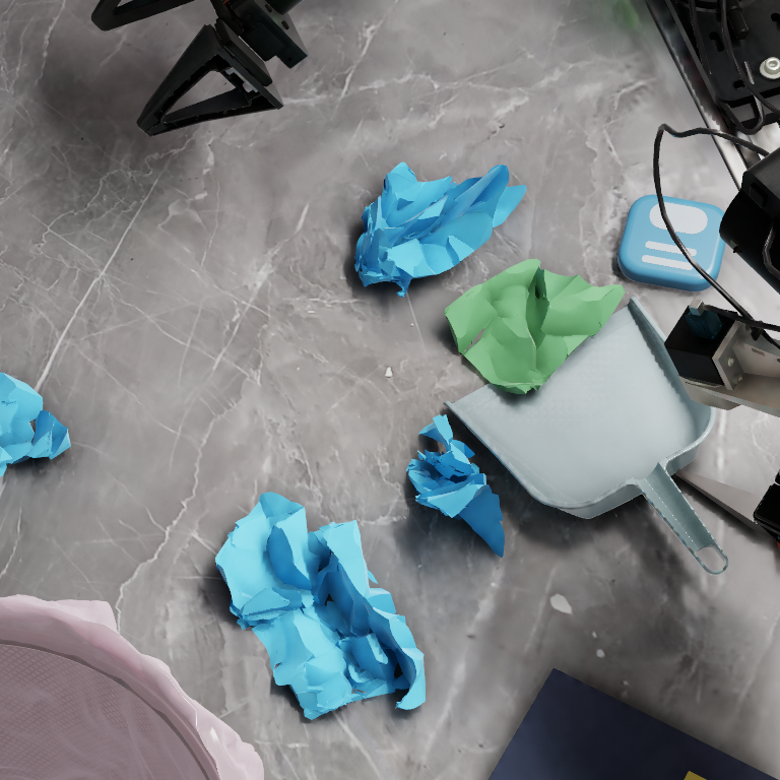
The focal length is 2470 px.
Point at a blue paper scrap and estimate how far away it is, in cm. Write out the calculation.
Location: (425, 234)
Opposite edges: (389, 172), (464, 258)
Size in pixels = √((464 − 389)² + (258 − 172)²) = 114 px
Real size ≈ 6.9 cm
Distance from the camera = focal length × real size / size in pixels = 2470 × 6.9 / 114 = 149.5 cm
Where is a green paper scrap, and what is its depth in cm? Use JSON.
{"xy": [551, 317], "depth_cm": 143.3}
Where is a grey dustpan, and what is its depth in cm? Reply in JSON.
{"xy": [603, 456], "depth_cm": 140.4}
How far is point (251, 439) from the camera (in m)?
1.44
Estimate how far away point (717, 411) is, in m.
1.41
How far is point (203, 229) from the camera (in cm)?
151.3
